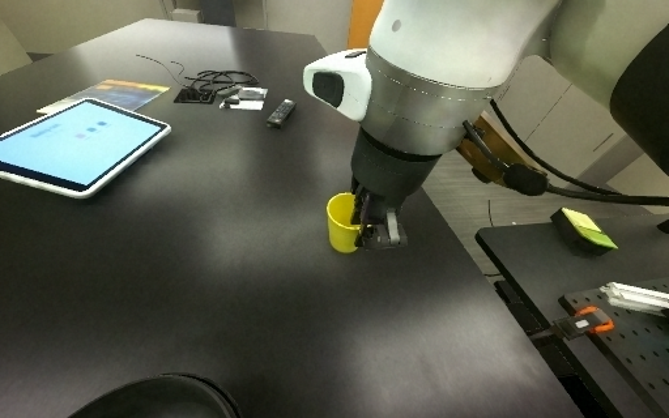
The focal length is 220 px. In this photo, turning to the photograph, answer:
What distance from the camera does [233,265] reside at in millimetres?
345

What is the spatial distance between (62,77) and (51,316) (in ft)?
3.105

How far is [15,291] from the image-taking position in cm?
28.7

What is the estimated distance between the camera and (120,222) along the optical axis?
37.7 centimetres

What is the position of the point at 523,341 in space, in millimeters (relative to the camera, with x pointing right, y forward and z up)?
(272, 314, -191)

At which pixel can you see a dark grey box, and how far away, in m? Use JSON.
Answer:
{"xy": [557, 220], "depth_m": 0.460}

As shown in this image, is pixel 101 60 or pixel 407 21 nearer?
pixel 407 21

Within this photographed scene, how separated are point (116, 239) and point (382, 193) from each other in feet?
1.418

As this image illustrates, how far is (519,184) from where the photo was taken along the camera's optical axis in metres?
0.131

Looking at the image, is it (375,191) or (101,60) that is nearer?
(375,191)

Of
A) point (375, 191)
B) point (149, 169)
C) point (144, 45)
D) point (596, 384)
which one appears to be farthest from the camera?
point (144, 45)

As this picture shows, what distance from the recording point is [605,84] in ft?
0.314

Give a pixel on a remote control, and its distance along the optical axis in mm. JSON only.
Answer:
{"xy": [281, 119], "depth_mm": 665}

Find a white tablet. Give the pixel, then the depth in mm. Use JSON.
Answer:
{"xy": [82, 163], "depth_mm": 406}

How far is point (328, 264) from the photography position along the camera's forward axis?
1.197ft

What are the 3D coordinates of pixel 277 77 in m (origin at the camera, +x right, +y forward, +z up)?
(-0.257, 0.983, 0.593)

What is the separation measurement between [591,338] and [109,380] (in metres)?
0.610

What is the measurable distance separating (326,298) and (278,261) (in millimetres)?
97

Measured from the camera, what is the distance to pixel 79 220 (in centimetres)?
37.2

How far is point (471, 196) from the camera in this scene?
172.7 centimetres
